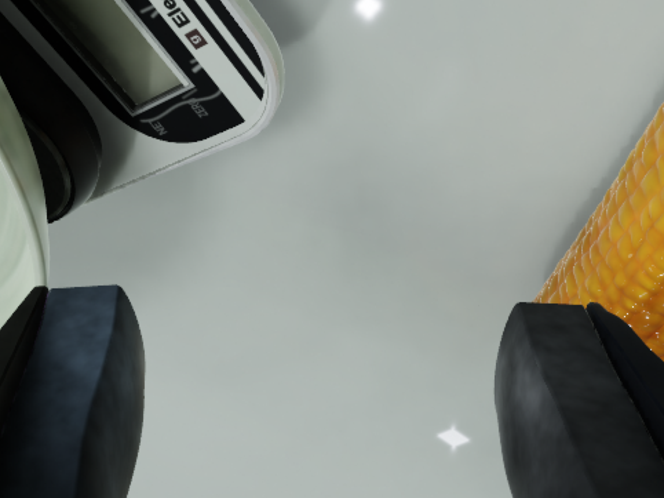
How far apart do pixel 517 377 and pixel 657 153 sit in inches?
3.02

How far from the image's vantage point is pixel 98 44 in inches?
7.17

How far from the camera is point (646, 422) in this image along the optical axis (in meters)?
0.09

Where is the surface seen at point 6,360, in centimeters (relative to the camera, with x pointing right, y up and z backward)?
(-3.9, -1.3, -9.7)

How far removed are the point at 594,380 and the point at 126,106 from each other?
0.432 feet

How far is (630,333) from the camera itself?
106mm

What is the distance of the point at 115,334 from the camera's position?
105 millimetres

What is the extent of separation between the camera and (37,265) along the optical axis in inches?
6.76

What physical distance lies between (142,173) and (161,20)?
0.159 feet

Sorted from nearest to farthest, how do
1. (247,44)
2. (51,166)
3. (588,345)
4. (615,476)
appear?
1. (615,476)
2. (588,345)
3. (247,44)
4. (51,166)

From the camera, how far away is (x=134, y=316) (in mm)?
114

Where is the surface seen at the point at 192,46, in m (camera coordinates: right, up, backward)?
(-0.030, 0.044, -0.172)

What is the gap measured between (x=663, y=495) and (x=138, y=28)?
13.9cm

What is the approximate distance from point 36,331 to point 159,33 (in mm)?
87

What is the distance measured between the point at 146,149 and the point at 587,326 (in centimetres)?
12.6

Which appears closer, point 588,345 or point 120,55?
point 588,345

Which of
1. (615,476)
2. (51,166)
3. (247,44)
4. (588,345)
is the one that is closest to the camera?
(615,476)

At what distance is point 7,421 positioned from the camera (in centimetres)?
9.3

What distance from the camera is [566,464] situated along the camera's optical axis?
8.8 centimetres

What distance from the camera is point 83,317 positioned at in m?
0.11

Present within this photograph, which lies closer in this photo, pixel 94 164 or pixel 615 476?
pixel 615 476

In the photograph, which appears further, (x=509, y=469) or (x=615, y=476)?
(x=509, y=469)

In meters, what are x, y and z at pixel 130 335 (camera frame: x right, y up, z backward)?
(-0.028, -0.012, -0.109)
